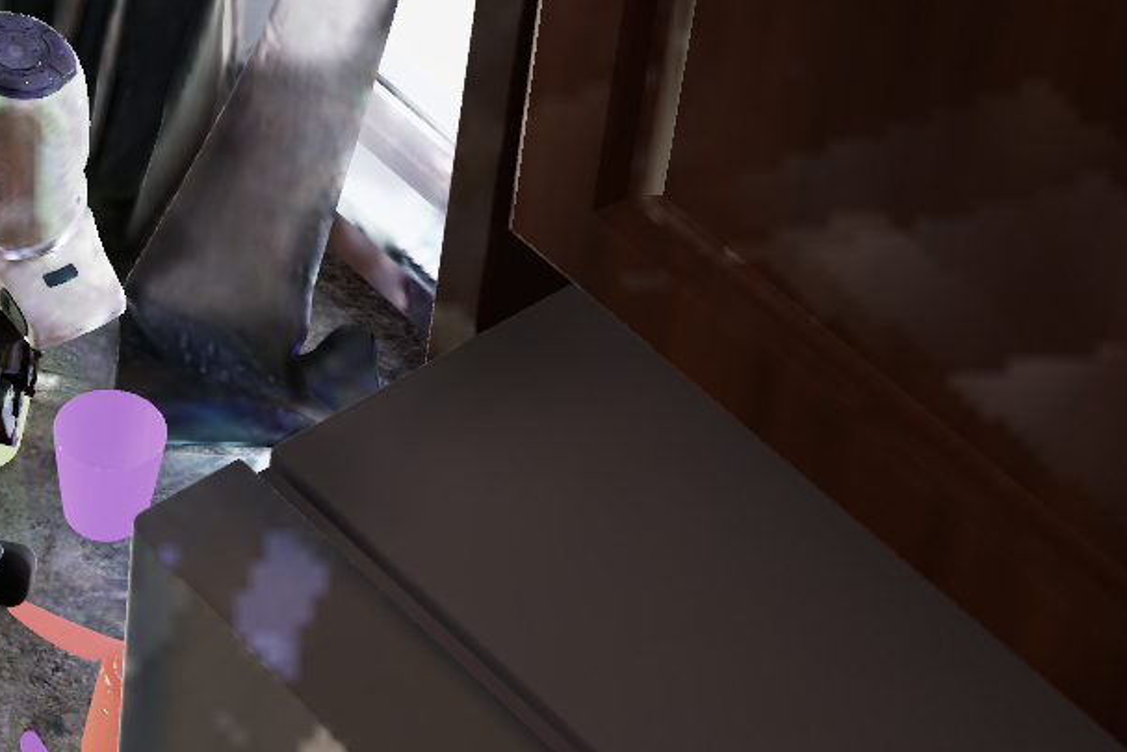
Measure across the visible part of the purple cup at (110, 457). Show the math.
Real span ~ 10.3 cm
Edge pixels: (110, 389), (110, 541)
Span in pixels = 541 - 389 = 152 px
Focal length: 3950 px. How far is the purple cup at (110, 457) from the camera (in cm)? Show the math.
Depth = focal length * real span / span in pixels = 3950 * 10.3 / 152 = 267.7 cm
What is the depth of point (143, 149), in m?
2.933
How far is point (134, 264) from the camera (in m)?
2.867
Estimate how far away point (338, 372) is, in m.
2.786
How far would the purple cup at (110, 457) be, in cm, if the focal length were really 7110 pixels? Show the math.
Depth = focal length * real span / span in pixels = 7110 * 10.3 / 152 = 481.8 cm
